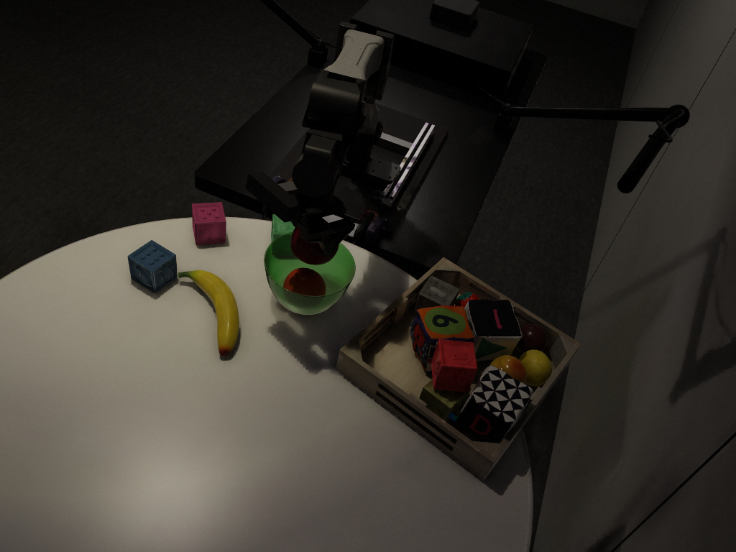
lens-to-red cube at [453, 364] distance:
0.979 metres
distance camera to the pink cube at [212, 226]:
1.193 metres
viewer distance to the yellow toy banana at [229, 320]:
1.061 metres
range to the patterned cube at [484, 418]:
0.973 metres
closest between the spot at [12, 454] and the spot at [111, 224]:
the spot at [12, 454]
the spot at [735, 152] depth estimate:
1.601 metres
